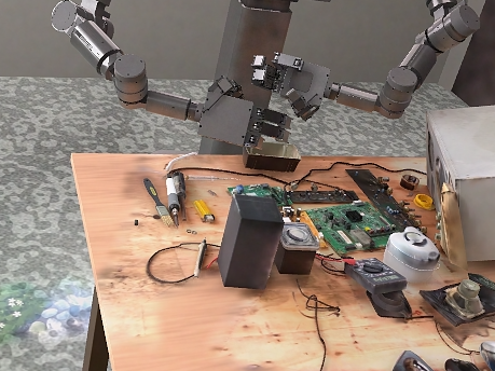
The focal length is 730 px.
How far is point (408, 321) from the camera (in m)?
1.362
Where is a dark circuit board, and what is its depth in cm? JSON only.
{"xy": [384, 191], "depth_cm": 177.2}
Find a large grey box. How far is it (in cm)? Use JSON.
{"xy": [478, 177], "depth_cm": 146.3}
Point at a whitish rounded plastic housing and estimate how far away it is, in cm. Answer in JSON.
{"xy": [407, 247], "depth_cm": 145.6}
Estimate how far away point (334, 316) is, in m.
1.336
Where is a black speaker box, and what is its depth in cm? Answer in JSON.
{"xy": [237, 261], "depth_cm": 132.5}
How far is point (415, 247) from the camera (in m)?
1.455
